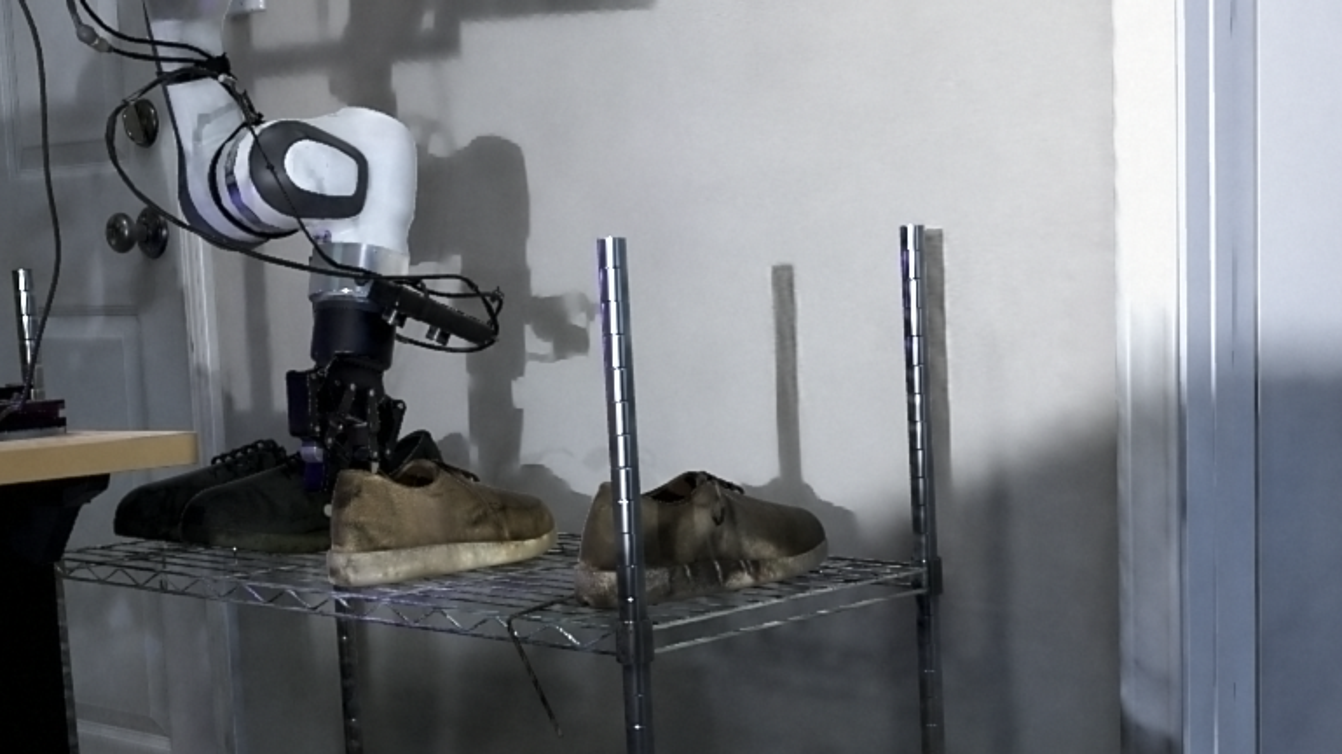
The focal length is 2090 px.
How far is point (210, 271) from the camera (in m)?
2.65
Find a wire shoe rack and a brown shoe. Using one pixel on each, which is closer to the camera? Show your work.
Wire shoe rack: pixel (620, 456), depth ~ 160.4 cm
Brown shoe: pixel (414, 538), depth ~ 191.6 cm
Depths: 160.4 < 191.6
Closer: wire shoe rack
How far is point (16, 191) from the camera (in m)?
2.94
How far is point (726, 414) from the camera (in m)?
2.13
